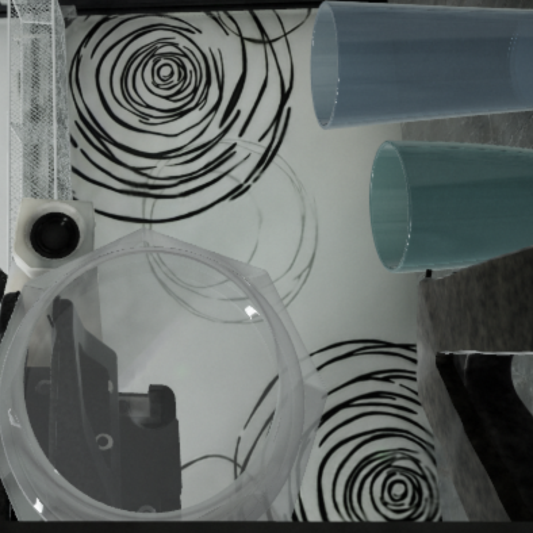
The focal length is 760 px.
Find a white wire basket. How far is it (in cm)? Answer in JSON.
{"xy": [61, 45], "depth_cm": 80.5}
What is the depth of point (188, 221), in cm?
83.6
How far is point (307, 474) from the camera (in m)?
0.777
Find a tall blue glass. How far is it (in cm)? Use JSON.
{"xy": [409, 73], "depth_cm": 46.2}
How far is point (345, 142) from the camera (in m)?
0.850
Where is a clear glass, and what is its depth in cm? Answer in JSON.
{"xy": [130, 349], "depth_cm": 14.6}
